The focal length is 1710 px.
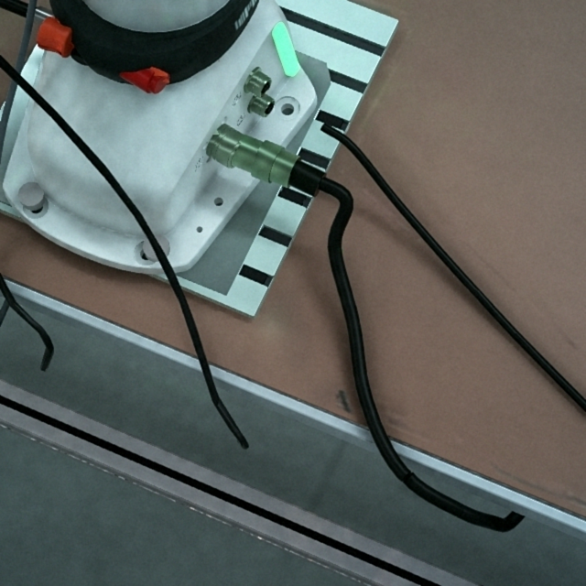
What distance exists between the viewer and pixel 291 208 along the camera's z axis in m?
1.100

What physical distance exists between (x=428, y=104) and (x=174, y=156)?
189mm

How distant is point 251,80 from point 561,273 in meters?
0.231

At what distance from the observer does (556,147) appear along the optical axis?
3.650ft

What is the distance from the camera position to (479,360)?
1.067m

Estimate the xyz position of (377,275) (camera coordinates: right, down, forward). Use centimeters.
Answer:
(5.4, -1.1, 109.0)

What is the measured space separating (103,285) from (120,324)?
29mm

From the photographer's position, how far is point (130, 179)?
1041 mm

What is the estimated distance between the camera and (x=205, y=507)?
1638 millimetres

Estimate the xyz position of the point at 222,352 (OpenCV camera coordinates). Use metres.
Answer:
(-0.045, 0.038, 1.079)

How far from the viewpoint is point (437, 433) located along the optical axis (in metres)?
1.053

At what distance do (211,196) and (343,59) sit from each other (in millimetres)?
132

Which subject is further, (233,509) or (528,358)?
(233,509)

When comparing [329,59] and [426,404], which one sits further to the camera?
[329,59]

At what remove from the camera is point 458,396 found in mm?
1060

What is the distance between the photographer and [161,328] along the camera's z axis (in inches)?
42.78

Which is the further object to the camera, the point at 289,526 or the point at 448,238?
the point at 289,526
